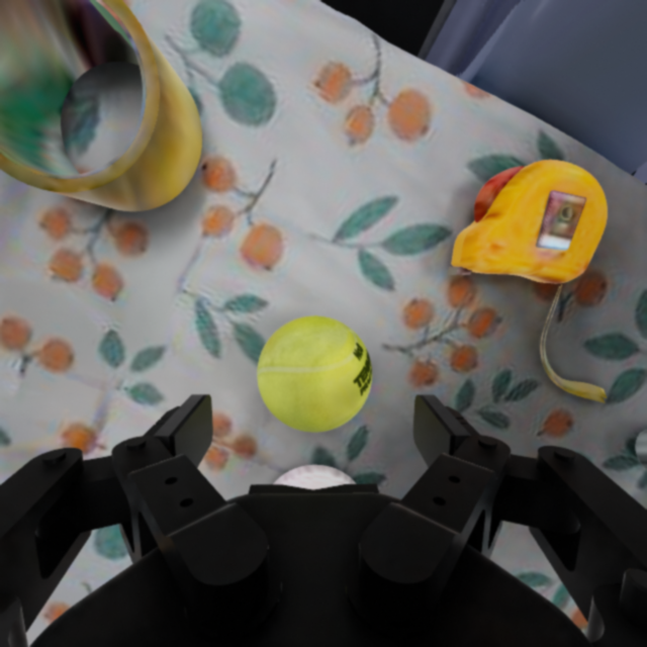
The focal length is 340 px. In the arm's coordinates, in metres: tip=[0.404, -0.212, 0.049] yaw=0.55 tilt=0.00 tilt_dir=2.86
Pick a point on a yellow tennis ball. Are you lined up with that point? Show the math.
Yellow tennis ball: pixel (313, 388)
Going straight down, the gripper lands at: (314, 393)
Gap right in the picture ≈ 0.000 m
Gap up in the picture ≈ 0.002 m
Picture right, in the arm's axes = (cos(yaw), sin(yaw)) = (cos(0.55), sin(0.55)) = (0.853, 0.523)
Picture up, in the arm's axes = (-sin(yaw), cos(yaw)) = (-0.523, 0.853)
Move = gap right × picture right + gap up × picture up = 0.000 × (0.853, 0.523) + 0.002 × (-0.523, 0.853) = (-0.001, 0.002) m
Target = tip + move = (0.404, -0.212) + (-0.001, 0.002) = (0.403, -0.210) m
Length of the move = √((-0.001)² + 0.002²) = 0.002 m
Lined up (within 0.02 m)? 0.002 < 0.02, so yes
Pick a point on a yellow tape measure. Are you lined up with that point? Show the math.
Yellow tape measure: pixel (521, 208)
Going straight down, the gripper lands at: (314, 393)
Gap right in the picture ≈ 0.113 m
Gap up in the picture ≈ 0.095 m
Picture right, in the arm's axes = (cos(yaw), sin(yaw)) = (cos(0.55), sin(0.55)) = (0.853, 0.523)
Picture up, in the arm's axes = (-sin(yaw), cos(yaw)) = (-0.523, 0.853)
Move = gap right × picture right + gap up × picture up = 0.113 × (0.853, 0.523) + 0.095 × (-0.523, 0.853) = (0.047, 0.140) m
Target = tip + move = (0.404, -0.212) + (0.047, 0.140) = (0.451, -0.072) m
Length of the move = √(0.047² + 0.140²) = 0.148 m
Lined up (within 0.02 m)? 0.148 ≥ 0.02, so no
